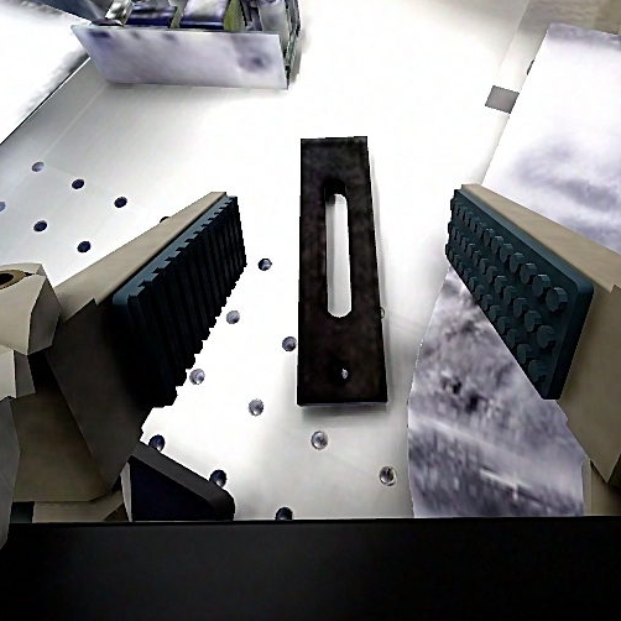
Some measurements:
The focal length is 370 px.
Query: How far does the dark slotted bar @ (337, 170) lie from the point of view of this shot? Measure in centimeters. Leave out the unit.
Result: 15.6
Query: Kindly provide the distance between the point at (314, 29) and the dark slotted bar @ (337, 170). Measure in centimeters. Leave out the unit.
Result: 11.1
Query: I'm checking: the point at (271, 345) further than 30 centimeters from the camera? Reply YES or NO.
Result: NO
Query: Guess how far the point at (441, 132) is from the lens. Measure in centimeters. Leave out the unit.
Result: 17.0
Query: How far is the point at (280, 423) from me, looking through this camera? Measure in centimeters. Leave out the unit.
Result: 13.5
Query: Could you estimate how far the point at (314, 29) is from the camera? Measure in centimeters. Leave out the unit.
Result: 20.2
